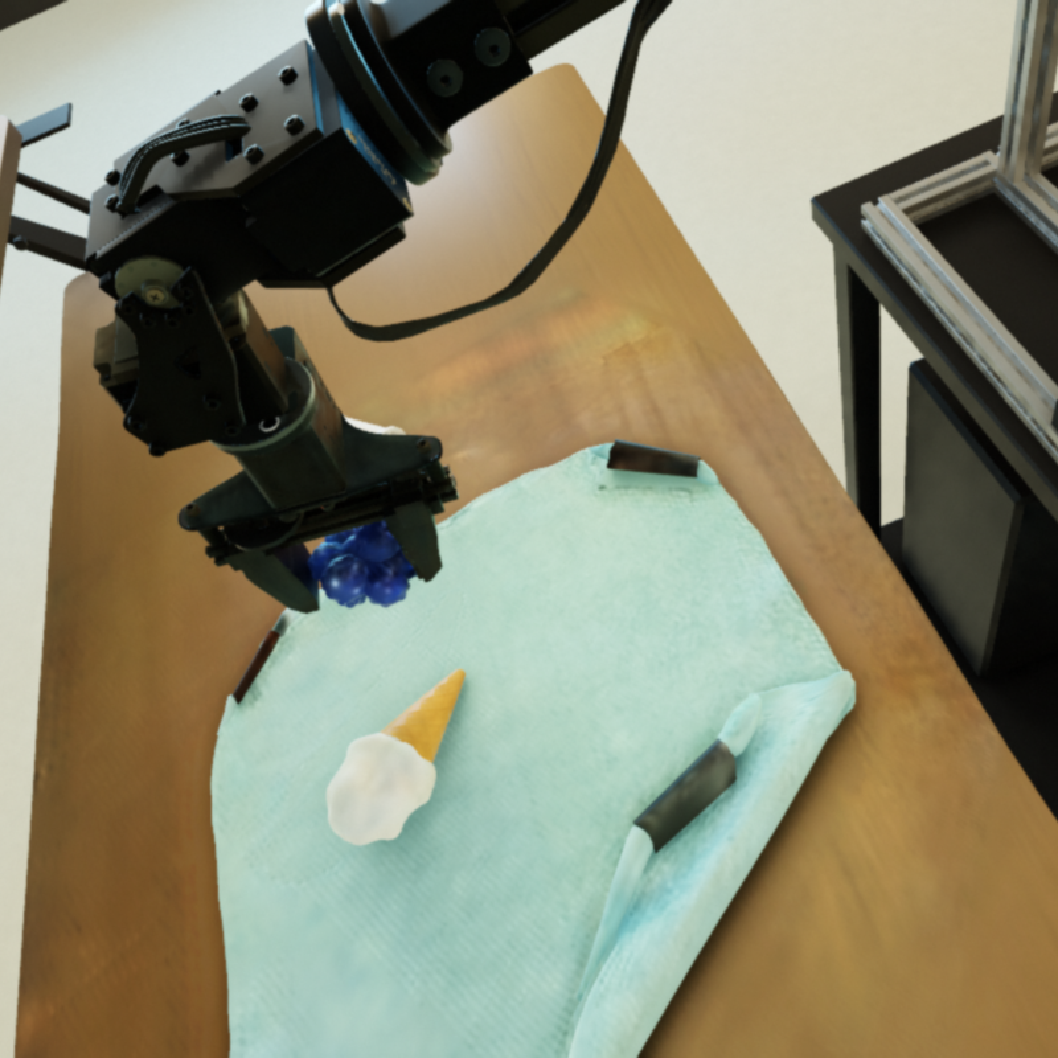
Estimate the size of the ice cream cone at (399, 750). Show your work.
Physical span ≈ 7.8 cm
Edge pixels: (352, 843), (432, 687)
Apparent span = √((432 − 352)² + (843 − 687)²) = 175 px
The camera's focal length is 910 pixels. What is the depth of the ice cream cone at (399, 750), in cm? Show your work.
Distance = focal length × physical span / apparent span = 910 × 7.8 / 175 = 40.6 cm
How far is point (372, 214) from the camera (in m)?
0.23
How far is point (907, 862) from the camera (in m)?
0.35
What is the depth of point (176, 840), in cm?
43.8
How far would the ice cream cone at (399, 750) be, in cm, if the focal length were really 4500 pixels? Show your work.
Distance = focal length × physical span / apparent span = 4500 × 7.8 / 175 = 200.6 cm
